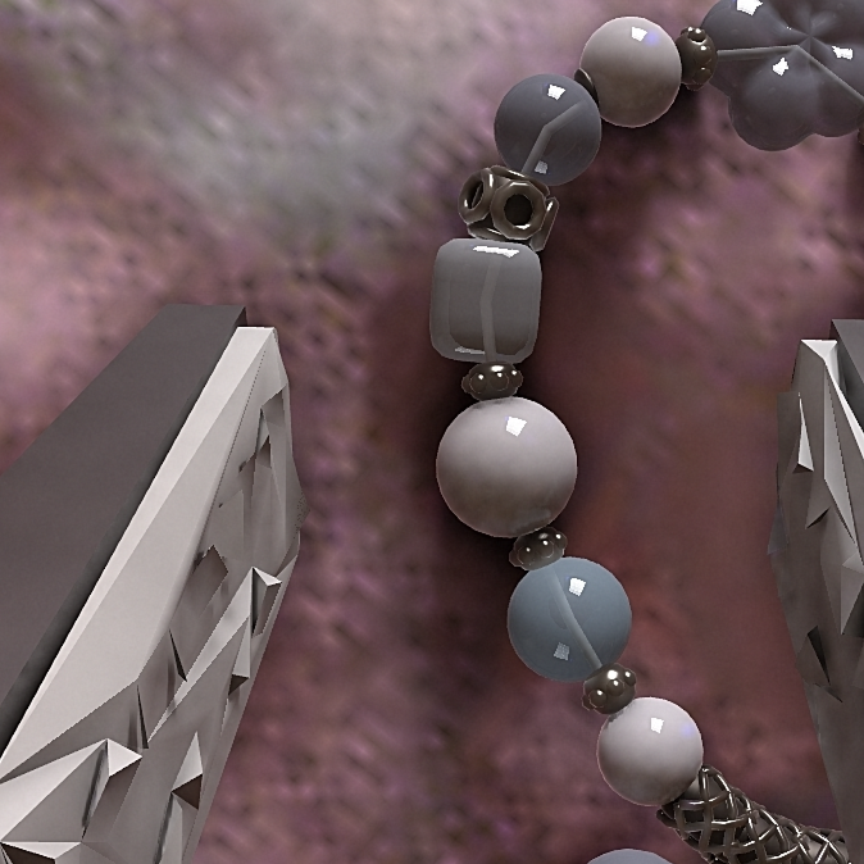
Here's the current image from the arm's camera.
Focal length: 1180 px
Up or down from the gripper's aim in the wrist cam: how far to the grey bead bracelet in metres?
Down by 0.006 m
Alignment to the surface at x=389, y=313, two components please: lateral and vertical. I need it in metres.
Left by 0.011 m, up by 0.000 m
How far should I advance the hand so its fingertips are level with the grey bead bracelet in metres?
0.008 m
How far must I push the gripper forward so the fingertips line up with the surface at x=389, y=313 in metres?
0.020 m
